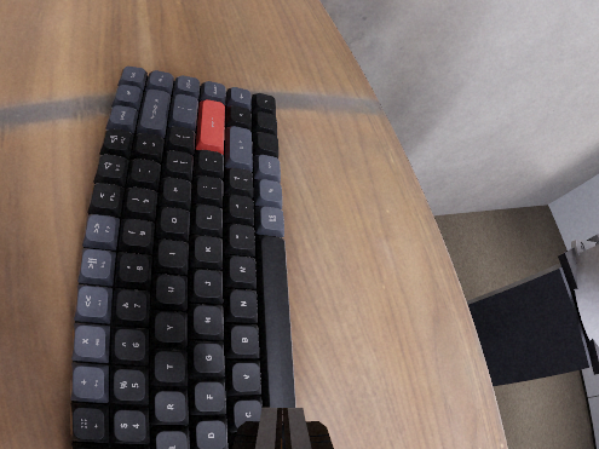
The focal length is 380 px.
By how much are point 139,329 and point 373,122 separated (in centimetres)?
26.9

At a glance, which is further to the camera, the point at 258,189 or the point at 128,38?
the point at 128,38

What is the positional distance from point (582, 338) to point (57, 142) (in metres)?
0.584

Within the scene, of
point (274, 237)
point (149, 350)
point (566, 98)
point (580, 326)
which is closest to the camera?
point (149, 350)

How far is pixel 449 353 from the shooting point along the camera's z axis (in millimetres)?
261

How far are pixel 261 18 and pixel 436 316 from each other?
0.321 meters

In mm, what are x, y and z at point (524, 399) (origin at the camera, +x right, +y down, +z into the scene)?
(1129, 841, 1483)

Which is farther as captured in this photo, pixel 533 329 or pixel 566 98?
pixel 566 98

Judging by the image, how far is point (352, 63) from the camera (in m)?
0.370

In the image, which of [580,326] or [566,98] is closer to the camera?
[580,326]

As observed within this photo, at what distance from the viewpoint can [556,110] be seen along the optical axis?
0.970 m

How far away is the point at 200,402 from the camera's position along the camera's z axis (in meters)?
0.158

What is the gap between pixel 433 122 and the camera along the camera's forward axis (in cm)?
87.2

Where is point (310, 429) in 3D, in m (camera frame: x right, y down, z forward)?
(0.004, 0.062, 0.103)

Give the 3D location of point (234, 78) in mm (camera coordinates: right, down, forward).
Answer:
(-52, -120, 286)

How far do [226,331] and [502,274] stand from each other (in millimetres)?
1941

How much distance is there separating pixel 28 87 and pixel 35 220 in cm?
10.9

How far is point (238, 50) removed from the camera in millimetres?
305

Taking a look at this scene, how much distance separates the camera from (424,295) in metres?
0.273

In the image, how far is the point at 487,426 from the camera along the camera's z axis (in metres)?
0.248

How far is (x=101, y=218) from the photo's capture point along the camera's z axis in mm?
173

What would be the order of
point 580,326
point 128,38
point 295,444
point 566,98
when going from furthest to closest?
point 566,98
point 580,326
point 128,38
point 295,444

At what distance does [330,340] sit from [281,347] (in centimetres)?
4.6
